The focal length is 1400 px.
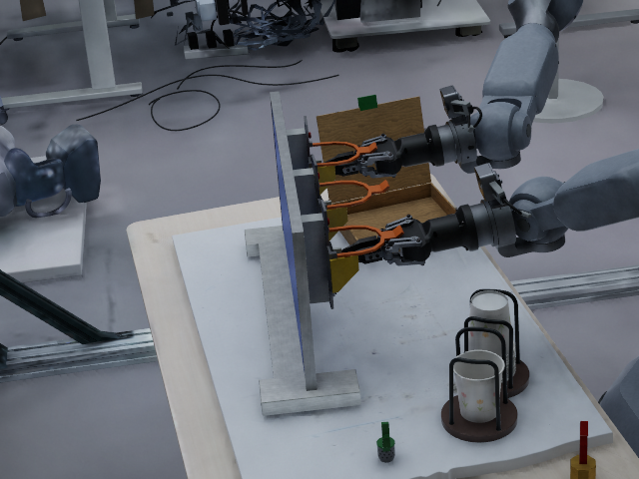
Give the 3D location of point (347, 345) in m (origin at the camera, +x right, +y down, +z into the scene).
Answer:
(0.044, 0.165, 2.162)

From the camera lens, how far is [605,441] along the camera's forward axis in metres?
1.929

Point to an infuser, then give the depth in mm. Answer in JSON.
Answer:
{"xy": [385, 451], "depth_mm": 1889}

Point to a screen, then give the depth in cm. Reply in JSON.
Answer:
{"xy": [289, 391], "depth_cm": 202.2}

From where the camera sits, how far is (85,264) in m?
3.750

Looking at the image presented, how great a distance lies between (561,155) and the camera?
411.6 centimetres

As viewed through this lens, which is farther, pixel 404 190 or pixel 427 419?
pixel 404 190

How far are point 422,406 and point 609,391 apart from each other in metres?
0.731

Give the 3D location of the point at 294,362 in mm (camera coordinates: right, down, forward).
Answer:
(-38, 184, 2086)

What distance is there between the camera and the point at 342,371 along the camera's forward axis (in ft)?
6.747

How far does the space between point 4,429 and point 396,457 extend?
1.459 m

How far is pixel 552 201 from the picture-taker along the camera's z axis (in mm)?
1966

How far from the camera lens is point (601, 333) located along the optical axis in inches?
128.99

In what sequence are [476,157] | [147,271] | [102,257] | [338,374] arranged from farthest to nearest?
[102,257], [147,271], [476,157], [338,374]

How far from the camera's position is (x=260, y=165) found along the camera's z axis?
13.808 ft

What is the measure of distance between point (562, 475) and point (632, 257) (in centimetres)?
177.2

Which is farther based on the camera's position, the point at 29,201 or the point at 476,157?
the point at 29,201

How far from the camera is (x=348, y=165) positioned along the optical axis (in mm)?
2267

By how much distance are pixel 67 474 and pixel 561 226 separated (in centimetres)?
141.9

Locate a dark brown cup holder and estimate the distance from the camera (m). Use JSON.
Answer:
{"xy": [507, 420], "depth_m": 1.947}
